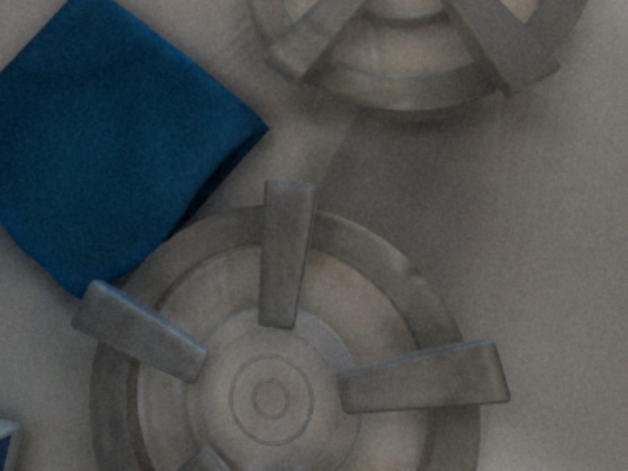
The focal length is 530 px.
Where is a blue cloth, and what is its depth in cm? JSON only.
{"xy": [75, 149], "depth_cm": 20.9}
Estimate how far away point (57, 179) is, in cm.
20.7
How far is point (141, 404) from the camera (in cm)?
18.9
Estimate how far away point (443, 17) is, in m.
0.20
